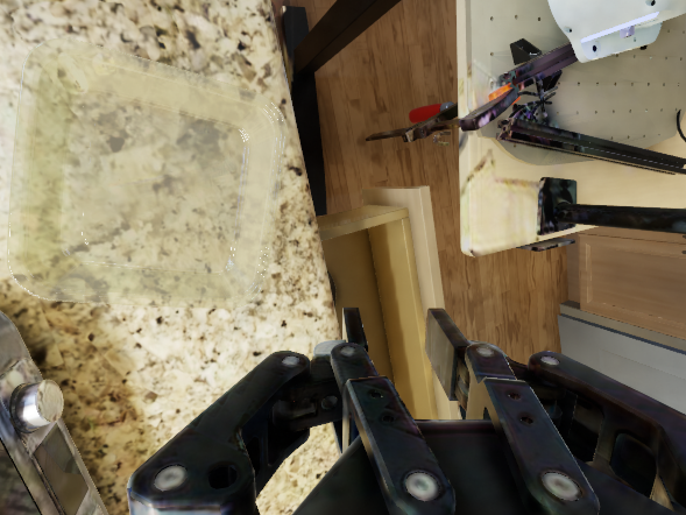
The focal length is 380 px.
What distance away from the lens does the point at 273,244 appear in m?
0.361

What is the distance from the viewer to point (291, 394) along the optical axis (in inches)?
4.40

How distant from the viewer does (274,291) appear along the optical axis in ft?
1.209

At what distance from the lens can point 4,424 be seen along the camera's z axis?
0.235 m

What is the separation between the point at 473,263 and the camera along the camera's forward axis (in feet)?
5.543

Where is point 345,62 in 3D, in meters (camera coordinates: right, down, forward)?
(0.008, -0.670, 1.301)

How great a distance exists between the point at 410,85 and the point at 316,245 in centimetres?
124.8

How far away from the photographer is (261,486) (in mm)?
100

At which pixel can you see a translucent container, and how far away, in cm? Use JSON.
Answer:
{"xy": [118, 138], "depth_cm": 29.0}

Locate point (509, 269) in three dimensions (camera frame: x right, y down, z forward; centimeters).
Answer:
(78.2, 5.8, 179.0)

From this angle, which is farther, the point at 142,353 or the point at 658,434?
the point at 142,353

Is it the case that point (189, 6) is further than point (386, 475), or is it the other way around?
point (189, 6)

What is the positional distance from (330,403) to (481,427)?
4.7 centimetres

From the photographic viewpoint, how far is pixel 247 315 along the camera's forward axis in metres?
0.361

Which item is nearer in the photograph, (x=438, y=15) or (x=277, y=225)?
(x=277, y=225)

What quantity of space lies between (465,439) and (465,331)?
175.2 centimetres

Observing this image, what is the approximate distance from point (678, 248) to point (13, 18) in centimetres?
188.5

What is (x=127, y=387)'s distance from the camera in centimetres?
32.6
